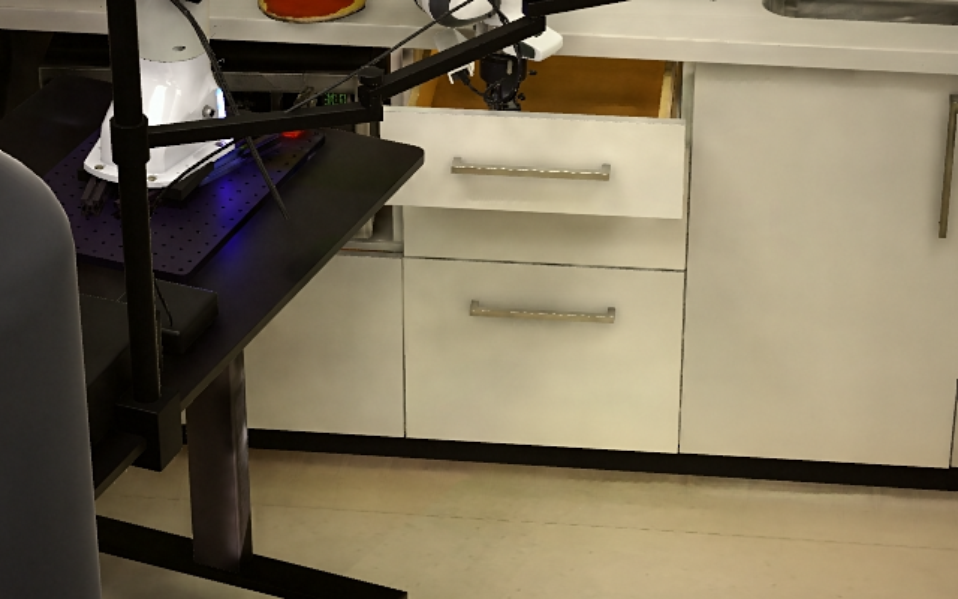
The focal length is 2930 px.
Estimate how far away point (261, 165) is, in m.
3.92
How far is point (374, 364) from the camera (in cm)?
485.1
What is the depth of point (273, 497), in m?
4.92
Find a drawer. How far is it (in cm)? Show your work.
Pixel: (557, 369)
Opposite edges: (404, 347), (680, 361)
Span in pixels = sqrt((680 - 404)^2 + (361 - 347)^2) = 276 px
Physical span: about 45.6 cm
Distance from the camera = focal length * physical span / span in pixels = 2930 * 45.6 / 276 = 484.1 cm
